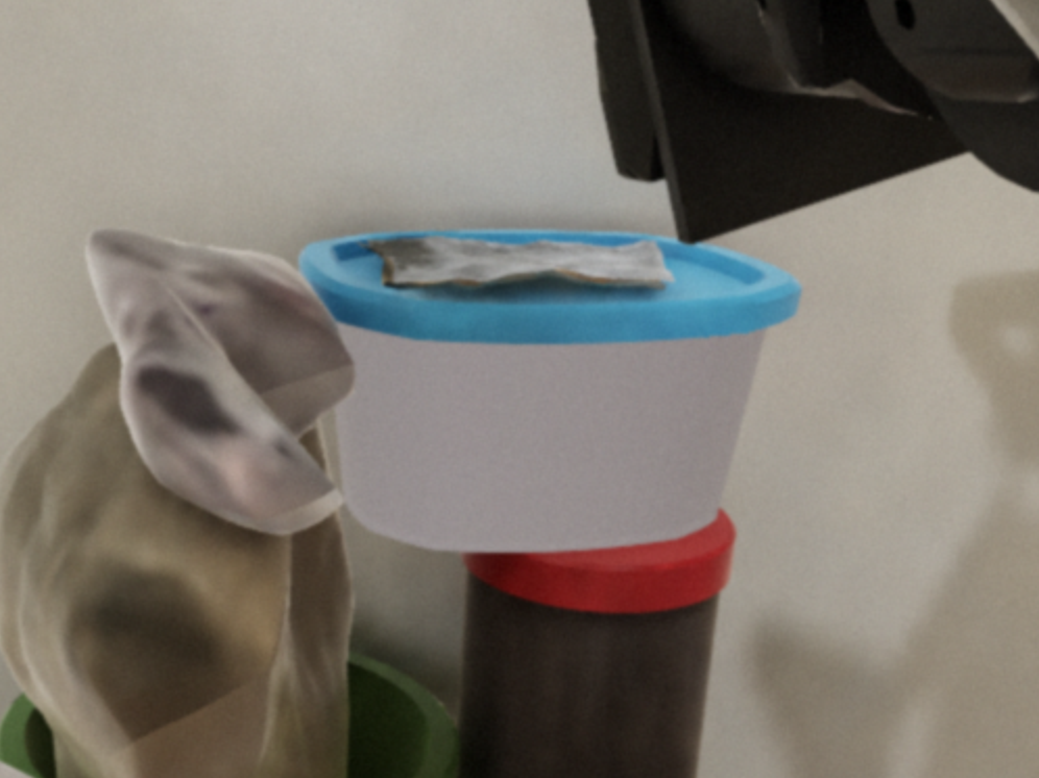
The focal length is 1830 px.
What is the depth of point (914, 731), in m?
0.761
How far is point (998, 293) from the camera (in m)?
0.690
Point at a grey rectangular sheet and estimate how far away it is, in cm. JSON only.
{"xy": [624, 265], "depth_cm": 60.1}
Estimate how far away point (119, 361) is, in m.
0.525
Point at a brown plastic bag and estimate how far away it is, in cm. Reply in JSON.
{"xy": [184, 608], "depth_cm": 47.0}
